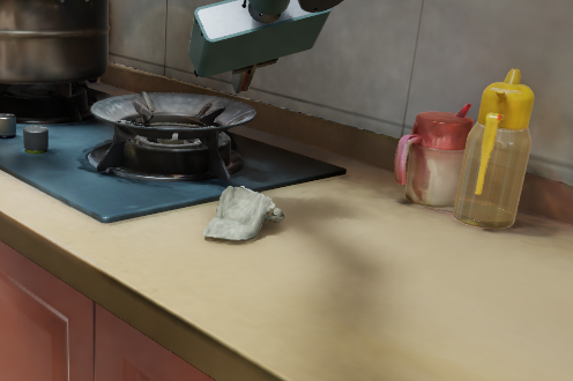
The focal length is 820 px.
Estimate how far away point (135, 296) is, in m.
0.834
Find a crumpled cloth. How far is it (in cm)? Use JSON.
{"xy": [227, 225], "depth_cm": 97.0}
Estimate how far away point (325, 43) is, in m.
1.334
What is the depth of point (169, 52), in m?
1.656
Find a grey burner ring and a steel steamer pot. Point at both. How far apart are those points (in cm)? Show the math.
Grey burner ring: at (233, 113), depth ~ 126.1 cm
Steel steamer pot: at (58, 20), depth ~ 134.3 cm
Offset across the image ~ 33.0 cm
Depth offset = 134.3 - 126.1 = 8.2 cm
Total distance = sqrt(offset across the image**2 + depth offset**2) = sqrt(33.0**2 + 8.2**2) = 34.0 cm
